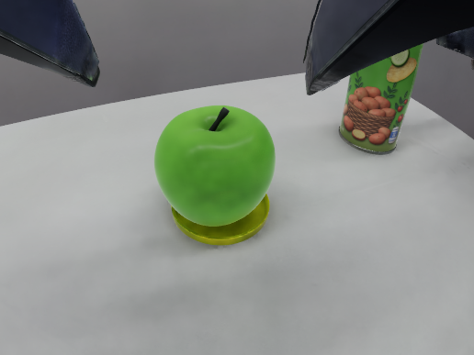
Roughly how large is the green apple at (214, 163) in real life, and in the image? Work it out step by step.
Actual size: about 7.9 cm
Endpoints: (214, 105), (214, 226)
Apparent size = 226 - 105 = 121 px
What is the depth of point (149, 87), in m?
0.734
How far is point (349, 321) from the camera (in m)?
0.153
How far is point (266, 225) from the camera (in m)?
0.217
